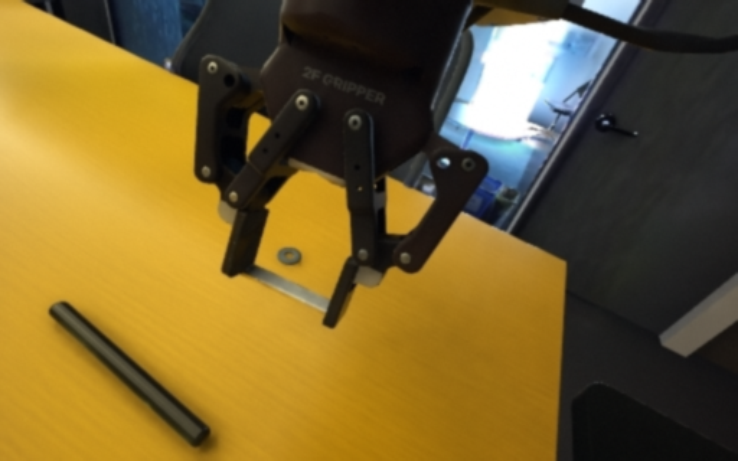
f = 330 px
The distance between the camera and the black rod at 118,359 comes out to 6.9 in.
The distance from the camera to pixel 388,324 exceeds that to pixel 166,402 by 3.3 in.
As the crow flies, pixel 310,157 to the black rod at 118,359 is 5.8 in.
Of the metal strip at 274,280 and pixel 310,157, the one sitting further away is the metal strip at 274,280.
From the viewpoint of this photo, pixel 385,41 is 4.5 in away.
